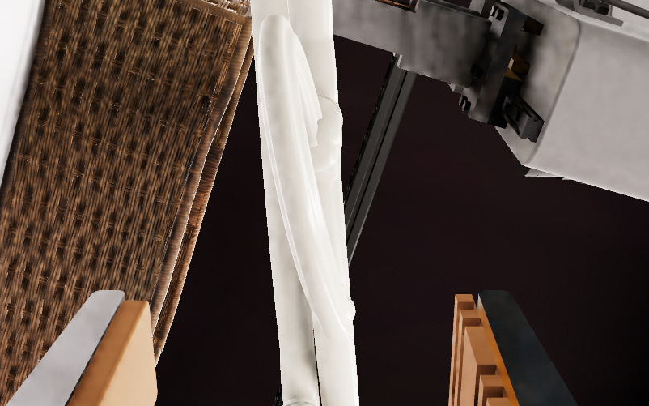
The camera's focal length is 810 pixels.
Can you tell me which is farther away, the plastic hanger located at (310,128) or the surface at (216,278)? The surface at (216,278).
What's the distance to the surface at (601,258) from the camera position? 1605 mm.
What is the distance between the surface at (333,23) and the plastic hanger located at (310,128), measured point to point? 118 mm.
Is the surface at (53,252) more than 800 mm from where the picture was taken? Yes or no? No.
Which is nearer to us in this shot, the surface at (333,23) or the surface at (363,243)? The surface at (333,23).
